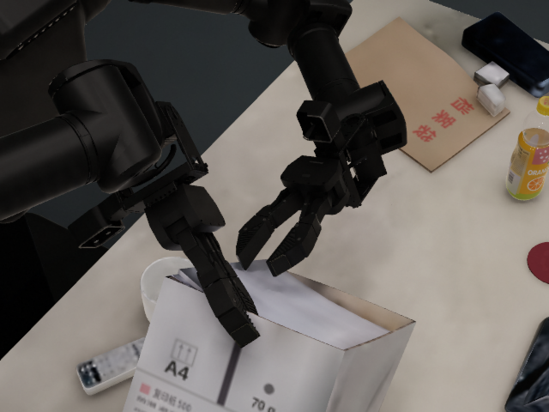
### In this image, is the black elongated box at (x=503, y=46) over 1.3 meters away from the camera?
Yes.

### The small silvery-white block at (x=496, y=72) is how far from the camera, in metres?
1.83

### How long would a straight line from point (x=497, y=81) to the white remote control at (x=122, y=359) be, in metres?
0.92

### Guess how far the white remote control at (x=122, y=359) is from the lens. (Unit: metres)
1.41

